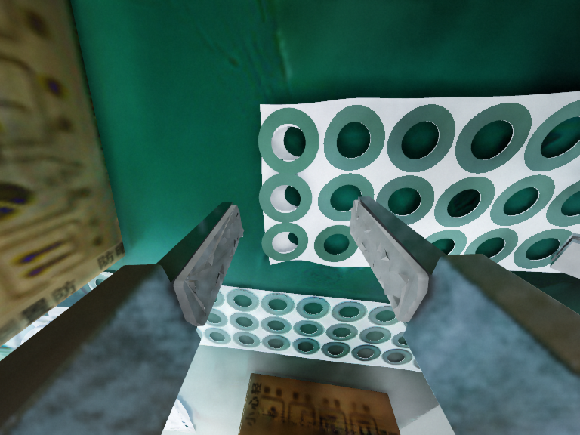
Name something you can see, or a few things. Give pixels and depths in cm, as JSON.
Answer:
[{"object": "green ring sticker", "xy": [282, 217], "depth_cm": 11.0}, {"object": "green sticker strip", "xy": [289, 319], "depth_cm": 17.2}]

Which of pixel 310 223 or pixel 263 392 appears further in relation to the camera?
pixel 263 392

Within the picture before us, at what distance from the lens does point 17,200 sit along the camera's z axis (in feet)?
0.253

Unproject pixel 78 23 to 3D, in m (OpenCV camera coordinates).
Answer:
(-0.098, -0.090, 0.079)

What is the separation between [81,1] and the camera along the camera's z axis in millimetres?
76

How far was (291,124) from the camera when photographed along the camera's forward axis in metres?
0.087

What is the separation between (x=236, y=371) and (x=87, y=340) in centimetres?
30.0

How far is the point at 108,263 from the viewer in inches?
5.21

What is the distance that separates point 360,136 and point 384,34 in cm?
4.0

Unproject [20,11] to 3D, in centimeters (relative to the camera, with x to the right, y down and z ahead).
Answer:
(-10.1, -7.7, 6.4)

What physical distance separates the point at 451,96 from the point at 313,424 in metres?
0.329

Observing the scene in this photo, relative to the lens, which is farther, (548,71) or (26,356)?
(548,71)

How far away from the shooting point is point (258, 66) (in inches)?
3.24

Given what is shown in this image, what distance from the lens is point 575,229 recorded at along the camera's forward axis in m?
0.107

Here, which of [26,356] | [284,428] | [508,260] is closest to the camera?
[26,356]

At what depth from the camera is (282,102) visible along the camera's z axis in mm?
89

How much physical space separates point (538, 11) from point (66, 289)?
10.82 inches

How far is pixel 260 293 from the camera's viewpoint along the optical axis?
155 mm
